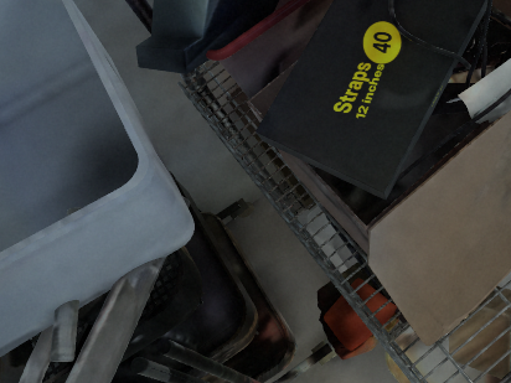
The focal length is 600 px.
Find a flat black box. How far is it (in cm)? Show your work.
Position in the image: (349, 132)
Endpoints: (310, 39), (435, 105)
Size in pixels = √((435 − 310)² + (105 − 39)²) = 141 px
Physical size ≈ 15.9 cm
Depth = focal length × physical size ÷ size in pixels = 600 × 15.9 ÷ 141 = 67.7 cm
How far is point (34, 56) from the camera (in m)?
0.895
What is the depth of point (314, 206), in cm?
134.2
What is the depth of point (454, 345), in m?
0.944
